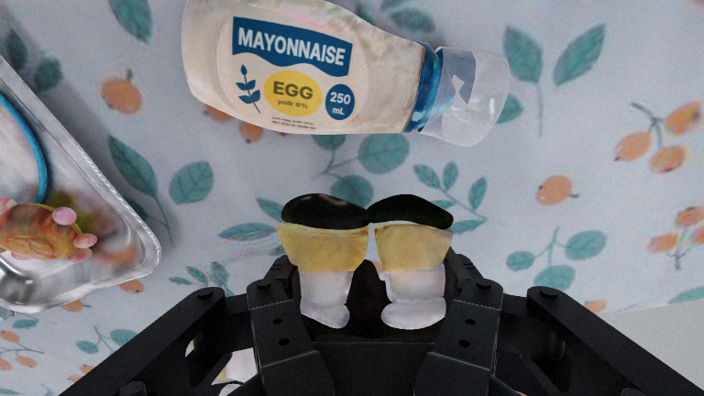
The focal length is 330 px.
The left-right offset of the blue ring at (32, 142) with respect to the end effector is 233 mm to the left.
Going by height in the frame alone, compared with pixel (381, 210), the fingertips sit lower.
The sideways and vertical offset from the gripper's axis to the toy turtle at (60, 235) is 229 mm to the left and 16 mm down.
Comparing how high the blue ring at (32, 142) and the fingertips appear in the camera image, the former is higher.
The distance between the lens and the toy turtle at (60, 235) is 241 mm.
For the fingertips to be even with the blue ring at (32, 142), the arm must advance 73 mm.
